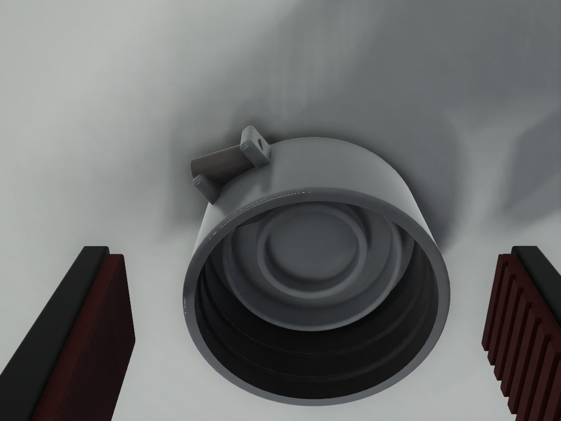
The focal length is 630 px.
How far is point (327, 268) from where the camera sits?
0.153 metres

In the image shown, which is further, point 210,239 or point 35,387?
point 210,239

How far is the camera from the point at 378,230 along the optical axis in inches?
5.81

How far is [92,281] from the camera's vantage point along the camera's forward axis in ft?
0.353

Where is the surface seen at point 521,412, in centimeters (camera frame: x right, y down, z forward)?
(4.0, 3.4, 10.5)

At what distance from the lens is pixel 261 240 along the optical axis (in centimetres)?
14.3

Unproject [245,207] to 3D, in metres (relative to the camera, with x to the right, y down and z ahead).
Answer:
(-0.006, -0.001, 0.116)

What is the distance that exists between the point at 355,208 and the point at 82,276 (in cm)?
6.4

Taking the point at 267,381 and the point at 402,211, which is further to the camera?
the point at 267,381

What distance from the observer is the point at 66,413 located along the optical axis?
0.280 ft

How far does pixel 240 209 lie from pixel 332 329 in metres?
0.056

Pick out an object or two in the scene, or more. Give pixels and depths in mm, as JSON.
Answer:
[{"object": "grey lid", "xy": [312, 307], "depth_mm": 158}]

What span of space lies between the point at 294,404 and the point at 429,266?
4.3 centimetres

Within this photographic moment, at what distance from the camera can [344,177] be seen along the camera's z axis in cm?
11.9

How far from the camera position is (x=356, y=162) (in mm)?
129

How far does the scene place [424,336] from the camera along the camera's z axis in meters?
0.131

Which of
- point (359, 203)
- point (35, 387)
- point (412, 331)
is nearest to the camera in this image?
point (35, 387)

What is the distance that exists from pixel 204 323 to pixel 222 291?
0.061ft
